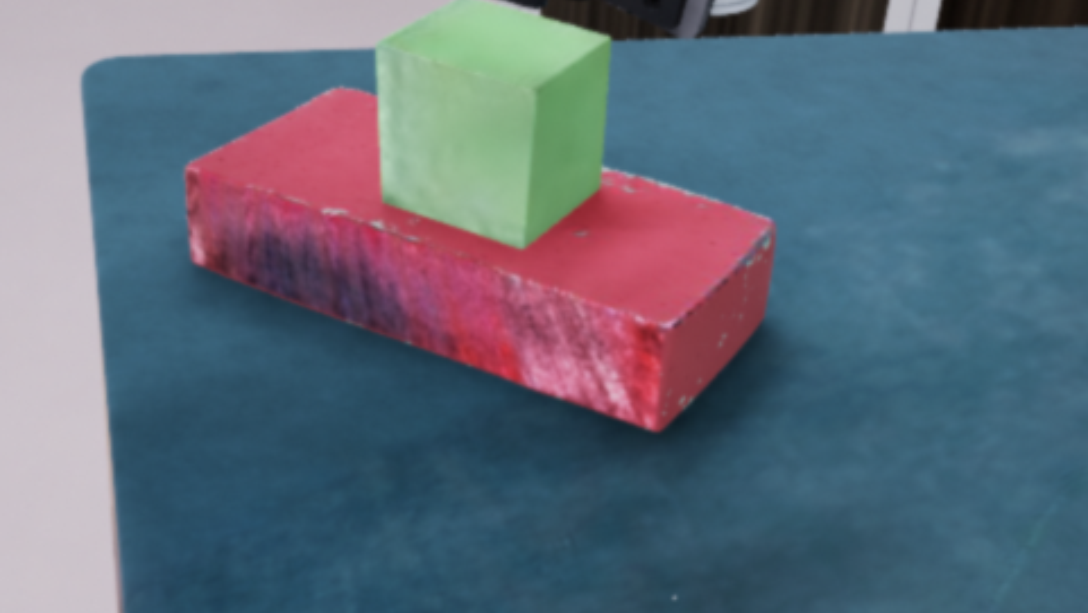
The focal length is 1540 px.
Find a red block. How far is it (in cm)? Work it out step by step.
Pixel: (329, 240)
Edge pixels: (206, 156), (748, 336)
Apparent size = √((748 - 206)² + (336 - 156)²) = 571 px
True size ≈ 24.4 cm
Distance from the camera = focal length · true size / apparent size = 1540 · 24.4 / 571 = 65.8 cm
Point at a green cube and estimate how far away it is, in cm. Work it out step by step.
Pixel: (464, 139)
Edge pixels: (479, 234), (496, 4)
Apparent size = √((496 - 479)² + (234 - 4)²) = 231 px
True size ≈ 9.9 cm
Distance from the camera = focal length · true size / apparent size = 1540 · 9.9 / 231 = 66.0 cm
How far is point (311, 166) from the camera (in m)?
0.661
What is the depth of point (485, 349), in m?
0.624
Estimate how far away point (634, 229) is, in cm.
64.1
